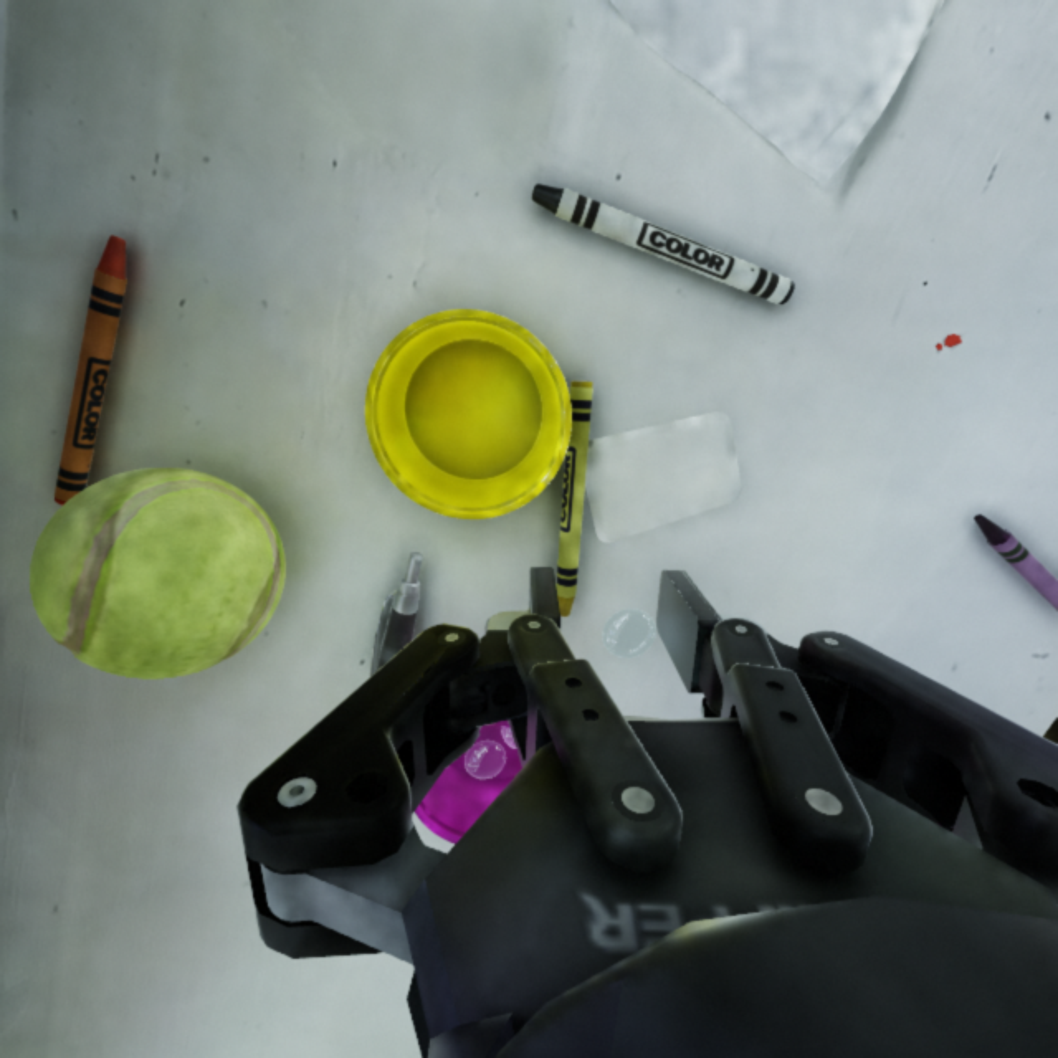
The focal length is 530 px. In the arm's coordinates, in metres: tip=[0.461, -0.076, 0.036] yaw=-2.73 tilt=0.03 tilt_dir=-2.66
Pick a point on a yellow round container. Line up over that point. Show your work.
Yellow round container: pixel (481, 457)
Where the gripper would land: (587, 560)
Gap right in the picture ≈ -0.041 m
Gap up in the picture ≈ 0.041 m
Picture right, in the arm's axes = (cos(yaw), sin(yaw)) = (cos(-2.73), sin(-2.73)) = (-0.916, -0.400)
Picture up, in the arm's axes = (-sin(yaw), cos(yaw)) = (0.400, -0.916)
Move = gap right · picture right + gap up · picture up = -0.041 · (-0.916, -0.400) + 0.041 · (0.400, -0.916) = (0.054, -0.021) m
New position = tip + move = (0.461, -0.076) + (0.054, -0.021) = (0.515, -0.097) m
Distance to move = √(0.054² + (-0.021)²) = 0.058 m
Already lined up (within 0.02 m)? 0.058 ≥ 0.02, so no
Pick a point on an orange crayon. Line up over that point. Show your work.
Orange crayon: pixel (101, 291)
Where the gripper would land: (587, 560)
Gap right in the picture ≈ -0.156 m
Gap up in the picture ≈ 0.089 m
Picture right, in the arm's axes = (cos(yaw), sin(yaw)) = (cos(-2.73), sin(-2.73)) = (-0.916, -0.400)
Picture up, in the arm's axes = (-sin(yaw), cos(yaw)) = (0.400, -0.916)
Move = gap right · picture right + gap up · picture up = -0.156 · (-0.916, -0.400) + 0.089 · (0.400, -0.916) = (0.178, -0.019) m
New position = tip + move = (0.461, -0.076) + (0.178, -0.019) = (0.639, -0.095) m
Distance to move = √(0.178² + (-0.019)²) = 0.179 m
Already lined up (within 0.02 m)? 0.179 ≥ 0.02, so no
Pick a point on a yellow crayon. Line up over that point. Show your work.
Yellow crayon: pixel (581, 389)
Where the gripper would land: (587, 560)
Gap right in the picture ≈ -0.008 m
Gap up in the picture ≈ 0.065 m
Picture right, in the arm's axes = (cos(yaw), sin(yaw)) = (cos(-2.73), sin(-2.73)) = (-0.916, -0.400)
Picture up, in the arm's axes = (-sin(yaw), cos(yaw)) = (0.400, -0.916)
Move = gap right · picture right + gap up · picture up = -0.008 · (-0.916, -0.400) + 0.065 · (0.400, -0.916) = (0.033, -0.056) m
New position = tip + move = (0.461, -0.076) + (0.033, -0.056) = (0.494, -0.132) m
Distance to move = √(0.033² + (-0.056)²) = 0.065 m
Already lined up (within 0.02 m)? 0.065 ≥ 0.02, so no
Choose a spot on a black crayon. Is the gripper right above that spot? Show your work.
Black crayon: pixel (767, 283)
Where the gripper would land: (587, 560)
Gap right in the picture ≈ 0.050 m
Gap up in the picture ≈ 0.098 m
Picture right, in the arm's axes = (cos(yaw), sin(yaw)) = (cos(-2.73), sin(-2.73)) = (-0.916, -0.400)
Picture up, in the arm's axes = (-sin(yaw), cos(yaw)) = (0.400, -0.916)
Move = gap right · picture right + gap up · picture up = 0.050 · (-0.916, -0.400) + 0.098 · (0.400, -0.916) = (-0.007, -0.110) m
New position = tip + move = (0.461, -0.076) + (-0.007, -0.110) = (0.454, -0.186) m
Distance to move = √((-0.007)² + (-0.110)²) = 0.110 m
Lined up (within 0.02 m)? 0.110 ≥ 0.02, so no
